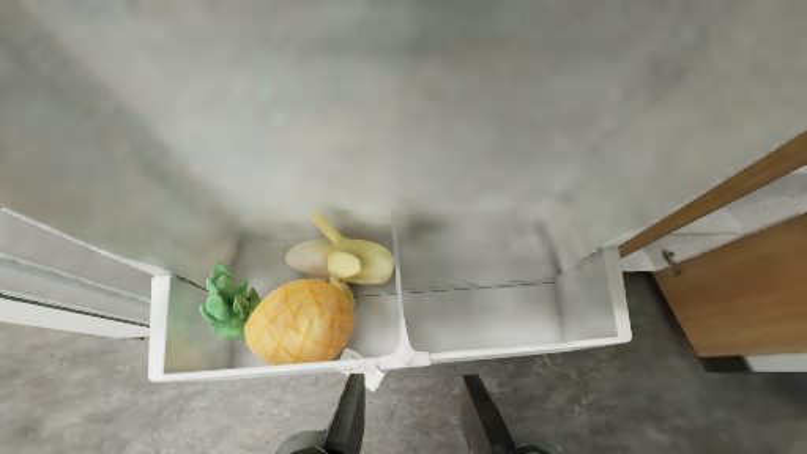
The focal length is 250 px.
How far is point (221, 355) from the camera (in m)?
0.256
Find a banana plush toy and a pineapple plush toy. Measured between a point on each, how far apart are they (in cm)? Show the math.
Banana plush toy: pixel (363, 260), depth ≈ 27.6 cm
Pineapple plush toy: pixel (290, 328), depth ≈ 20.8 cm
Difference in the image plane ≈ 7.0 cm
Depth difference = 27.6 - 20.8 = 6.8 cm
Distance = √(difference in the image plane² + depth difference²) = √(7.0² + 6.8²) = 9.8 cm
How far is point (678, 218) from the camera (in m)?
0.716
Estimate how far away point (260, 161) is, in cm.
23.1
